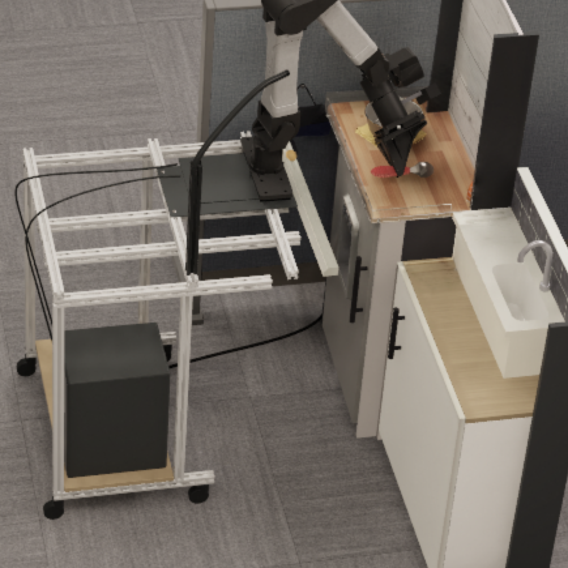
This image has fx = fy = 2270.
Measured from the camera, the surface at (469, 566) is 14.7 ft away.
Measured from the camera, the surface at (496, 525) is 14.6 ft away.
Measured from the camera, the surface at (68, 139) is 18.5 ft away.
